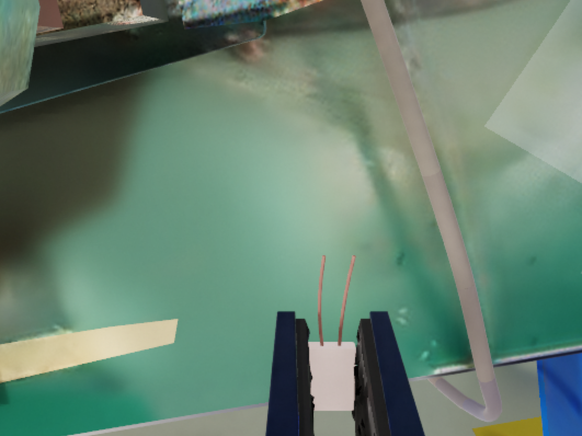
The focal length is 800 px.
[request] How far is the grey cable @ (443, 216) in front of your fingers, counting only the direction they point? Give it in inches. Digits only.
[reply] 2.3
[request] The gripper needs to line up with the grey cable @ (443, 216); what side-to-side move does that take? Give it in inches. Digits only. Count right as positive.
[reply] 1.3
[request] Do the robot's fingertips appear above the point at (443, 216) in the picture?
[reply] no
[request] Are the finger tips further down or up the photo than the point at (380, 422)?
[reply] up
